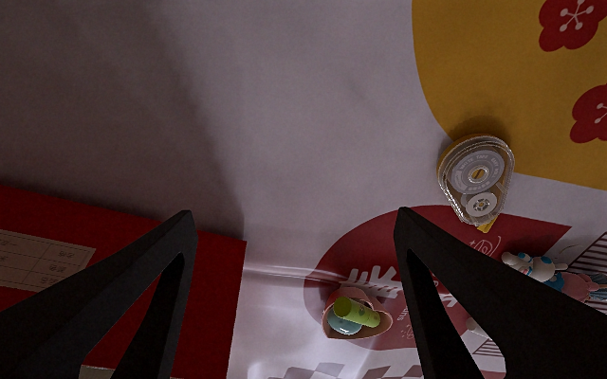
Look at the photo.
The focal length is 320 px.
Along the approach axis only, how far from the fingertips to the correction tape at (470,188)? Still 9.6 centimetres.
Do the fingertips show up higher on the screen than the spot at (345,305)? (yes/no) Yes.
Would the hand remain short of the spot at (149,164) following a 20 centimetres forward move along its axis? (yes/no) no
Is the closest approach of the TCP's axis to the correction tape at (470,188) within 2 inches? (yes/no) no
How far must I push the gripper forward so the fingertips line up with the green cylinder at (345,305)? I'd say 7.3 centimetres.
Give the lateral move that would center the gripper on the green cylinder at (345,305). Just about 4.0 centimetres to the right.
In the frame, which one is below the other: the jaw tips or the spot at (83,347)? In the frame, the spot at (83,347) is below the jaw tips.
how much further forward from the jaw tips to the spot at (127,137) About 10.6 centimetres.
